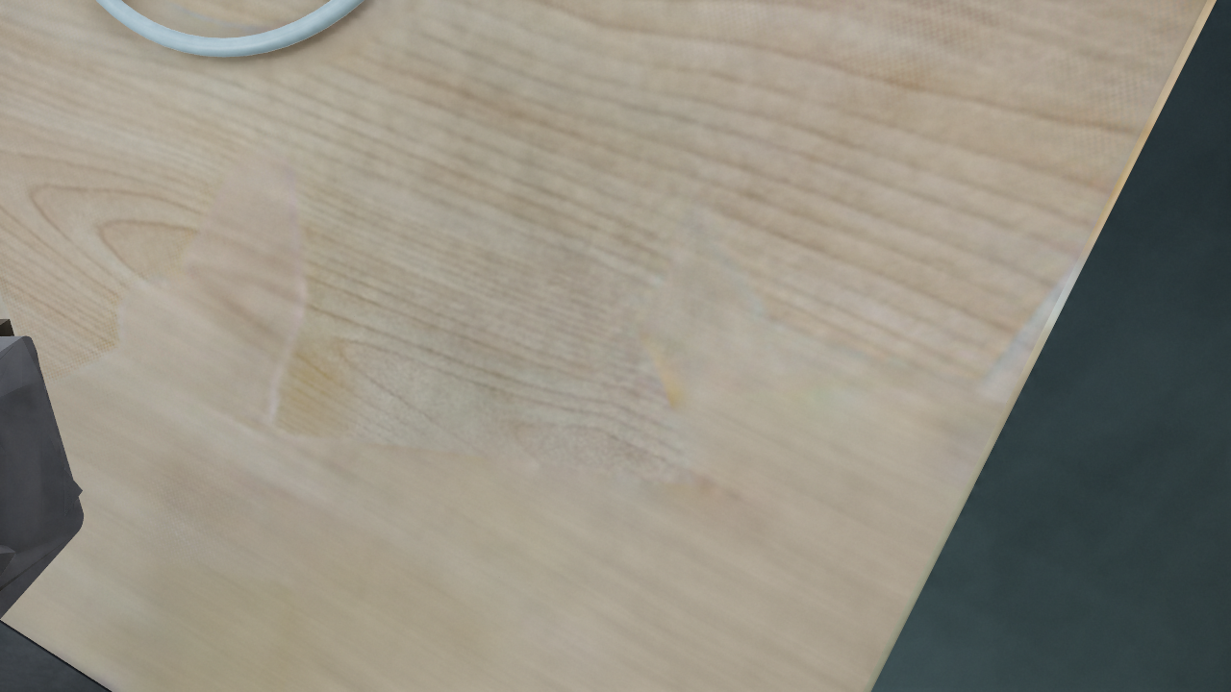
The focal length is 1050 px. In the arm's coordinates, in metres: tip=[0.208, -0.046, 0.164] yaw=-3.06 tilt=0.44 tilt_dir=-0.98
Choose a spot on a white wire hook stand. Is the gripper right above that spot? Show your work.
White wire hook stand: pixel (243, 48)
Spot straight below the gripper: (851, 337)
Error right in the image ≈ -0.168 m
Error up in the image ≈ 0.088 m
Image right, in the arm's axes = (cos(yaw), sin(yaw)) = (cos(-3.06), sin(-3.06)) = (-0.997, -0.082)
Image up, in the arm's axes = (-sin(yaw), cos(yaw)) = (0.082, -0.997)
Move = error right × image right + error up × image up = -0.168 × (-0.997, -0.082) + 0.088 × (0.082, -0.997) = (0.175, -0.074) m
Goal = tip + move = (0.208, -0.046) + (0.175, -0.074) = (0.383, -0.120) m
Length of the move = √(0.175² + (-0.074)²) = 0.190 m
Lined up (within 0.02 m)? 0.190 ≥ 0.02, so no
